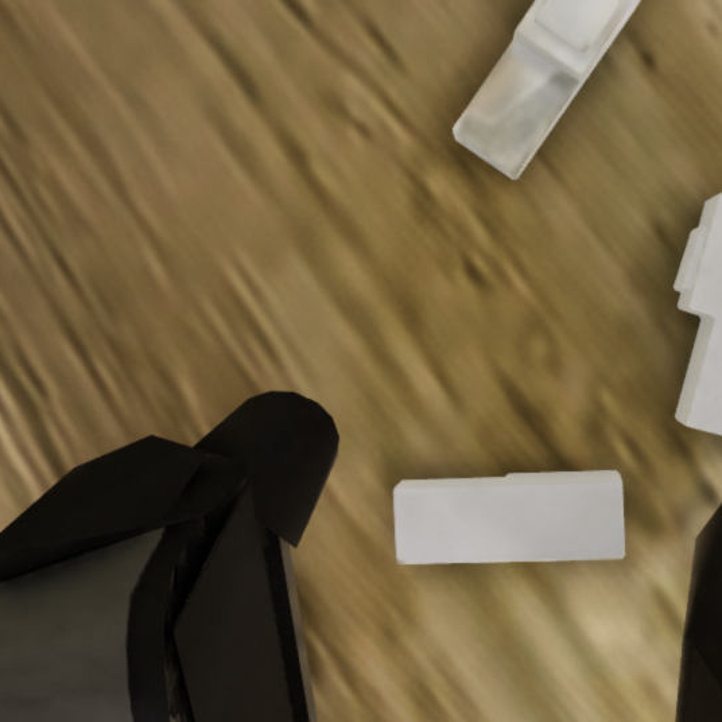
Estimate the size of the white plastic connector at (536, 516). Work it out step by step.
Physical size ≈ 2.6 cm
Endpoints: (394, 521), (623, 514)
Size in pixels = √((623 - 394)² + (521 - 514)²) = 229 px
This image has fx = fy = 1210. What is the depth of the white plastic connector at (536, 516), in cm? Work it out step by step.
Depth = focal length · physical size / size in pixels = 1210 · 2.6 / 229 = 13.7 cm
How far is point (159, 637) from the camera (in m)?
0.08
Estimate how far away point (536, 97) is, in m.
0.14
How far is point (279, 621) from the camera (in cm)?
10.7
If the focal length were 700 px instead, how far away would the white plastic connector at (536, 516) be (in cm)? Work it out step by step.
Depth = focal length · physical size / size in pixels = 700 · 2.6 / 229 = 7.9 cm
